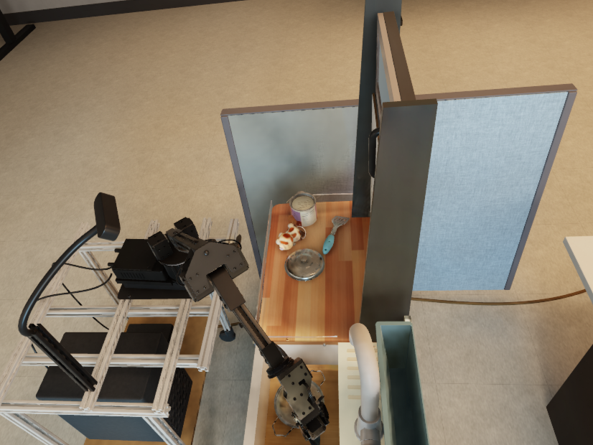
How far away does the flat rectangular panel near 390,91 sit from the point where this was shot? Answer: Roughly 575 millimetres.
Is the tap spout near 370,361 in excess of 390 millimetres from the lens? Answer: Yes.
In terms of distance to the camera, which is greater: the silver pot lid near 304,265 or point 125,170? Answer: Point 125,170.
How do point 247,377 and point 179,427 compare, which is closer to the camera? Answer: Point 179,427.
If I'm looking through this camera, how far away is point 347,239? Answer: Roughly 1044 millimetres.
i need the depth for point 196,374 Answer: Roughly 1232 millimetres.
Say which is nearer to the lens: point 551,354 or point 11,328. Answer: Point 551,354.
